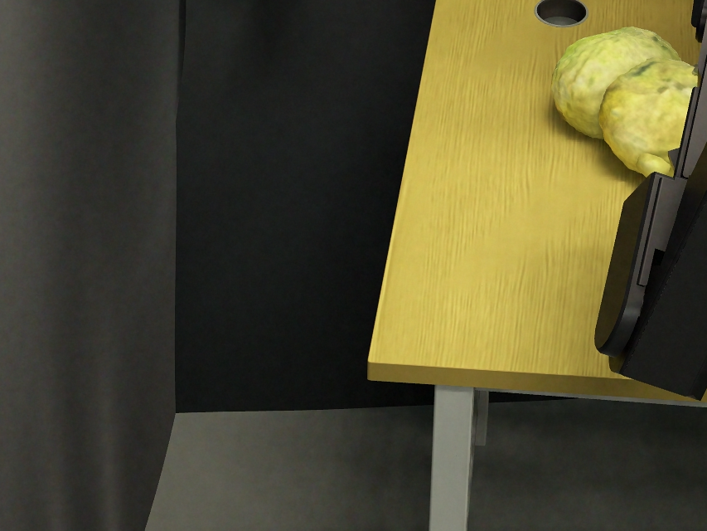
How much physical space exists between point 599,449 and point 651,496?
10.9cm

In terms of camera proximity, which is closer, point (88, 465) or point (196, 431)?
point (88, 465)

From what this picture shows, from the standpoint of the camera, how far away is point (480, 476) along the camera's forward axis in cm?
402.9

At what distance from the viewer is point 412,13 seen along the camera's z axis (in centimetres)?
388.3

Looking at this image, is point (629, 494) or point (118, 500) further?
point (629, 494)

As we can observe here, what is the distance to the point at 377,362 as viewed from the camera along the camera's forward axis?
3.074m

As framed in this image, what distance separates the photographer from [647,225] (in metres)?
2.715

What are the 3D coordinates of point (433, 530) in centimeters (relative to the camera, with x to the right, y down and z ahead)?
(8.6, 28.2, 325.8)

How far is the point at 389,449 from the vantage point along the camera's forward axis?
4.067 meters

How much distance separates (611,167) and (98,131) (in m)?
0.564

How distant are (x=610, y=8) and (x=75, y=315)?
0.738 meters

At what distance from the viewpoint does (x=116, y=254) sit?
351.7 cm

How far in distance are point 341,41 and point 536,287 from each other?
2.571ft

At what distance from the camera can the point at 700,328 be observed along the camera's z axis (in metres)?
2.677

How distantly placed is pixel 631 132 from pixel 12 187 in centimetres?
71.2

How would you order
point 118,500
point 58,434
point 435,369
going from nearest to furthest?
point 435,369 → point 58,434 → point 118,500

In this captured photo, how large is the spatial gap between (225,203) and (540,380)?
902mm

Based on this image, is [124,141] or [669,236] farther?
[124,141]

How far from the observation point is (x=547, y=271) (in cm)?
318.8

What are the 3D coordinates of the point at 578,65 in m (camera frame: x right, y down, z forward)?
(0.246, -0.218, 3.329)

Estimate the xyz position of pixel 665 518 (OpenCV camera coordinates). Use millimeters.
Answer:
(405, 328, 3974)

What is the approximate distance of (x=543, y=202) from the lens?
10.757ft

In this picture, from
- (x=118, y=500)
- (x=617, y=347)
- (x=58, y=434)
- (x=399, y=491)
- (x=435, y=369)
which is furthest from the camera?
(x=399, y=491)
